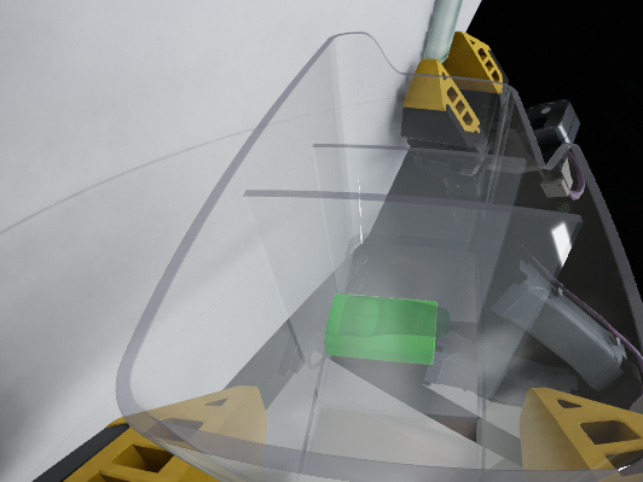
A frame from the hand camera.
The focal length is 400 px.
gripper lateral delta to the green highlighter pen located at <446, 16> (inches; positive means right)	1.3
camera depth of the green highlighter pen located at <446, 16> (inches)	8.5
